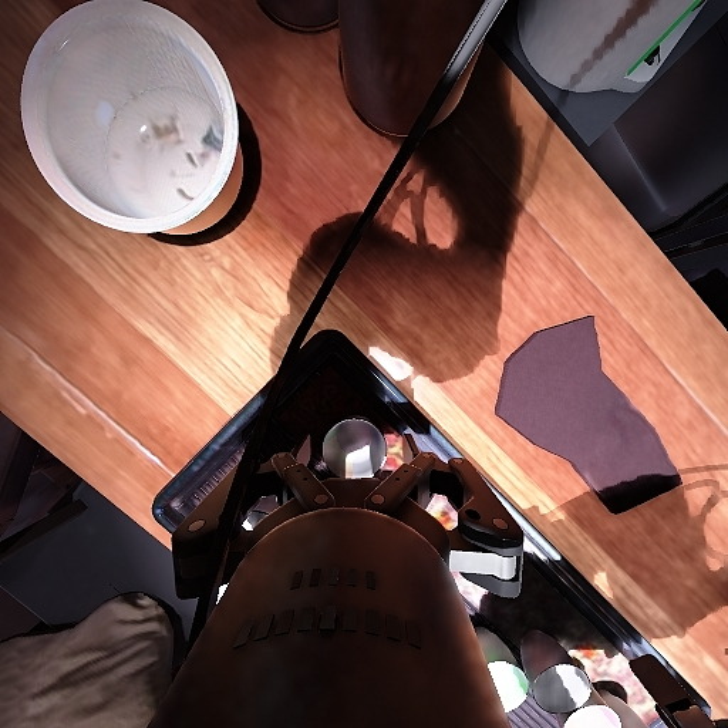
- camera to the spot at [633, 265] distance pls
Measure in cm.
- 24.8 cm.
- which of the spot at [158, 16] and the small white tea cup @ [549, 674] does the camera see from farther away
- The small white tea cup @ [549, 674].
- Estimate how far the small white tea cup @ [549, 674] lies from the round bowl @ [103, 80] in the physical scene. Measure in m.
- 0.716 m.
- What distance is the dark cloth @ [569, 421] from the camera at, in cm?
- 25.9 cm.
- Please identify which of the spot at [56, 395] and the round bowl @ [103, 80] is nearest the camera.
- The round bowl @ [103, 80].
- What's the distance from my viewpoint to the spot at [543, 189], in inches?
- 9.5 in.
